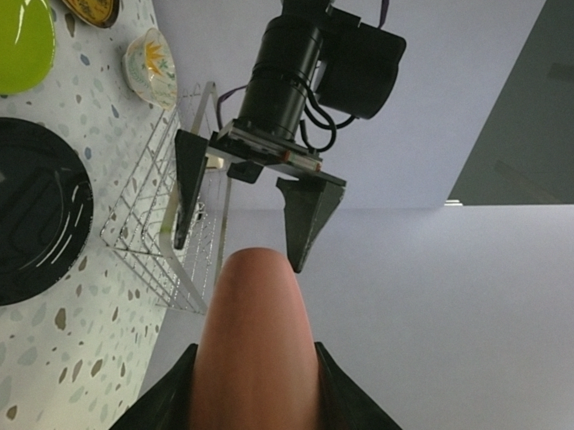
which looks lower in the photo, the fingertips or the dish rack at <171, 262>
The fingertips.
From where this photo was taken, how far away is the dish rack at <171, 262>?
29.1 centimeters.
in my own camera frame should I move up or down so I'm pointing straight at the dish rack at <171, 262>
Up.
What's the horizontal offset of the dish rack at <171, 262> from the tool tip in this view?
Left: 10.3 centimeters.
